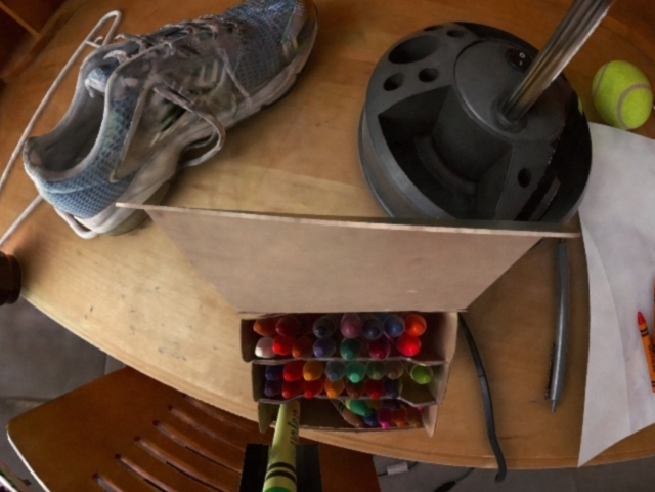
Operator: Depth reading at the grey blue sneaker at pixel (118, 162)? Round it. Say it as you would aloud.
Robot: eighteen centimetres
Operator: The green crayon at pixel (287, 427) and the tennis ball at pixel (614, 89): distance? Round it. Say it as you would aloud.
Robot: thirty-two centimetres
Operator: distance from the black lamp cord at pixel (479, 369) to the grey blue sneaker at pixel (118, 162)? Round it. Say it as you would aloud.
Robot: twenty-eight centimetres
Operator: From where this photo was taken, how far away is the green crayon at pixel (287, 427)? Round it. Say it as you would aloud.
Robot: ten centimetres
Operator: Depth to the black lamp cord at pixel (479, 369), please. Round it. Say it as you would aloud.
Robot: twenty centimetres
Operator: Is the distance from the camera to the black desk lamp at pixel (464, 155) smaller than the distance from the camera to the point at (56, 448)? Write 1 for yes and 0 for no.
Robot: 1
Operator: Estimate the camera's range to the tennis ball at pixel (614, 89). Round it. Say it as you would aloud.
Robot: seventeen centimetres
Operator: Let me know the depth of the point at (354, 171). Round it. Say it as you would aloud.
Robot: twenty-three centimetres
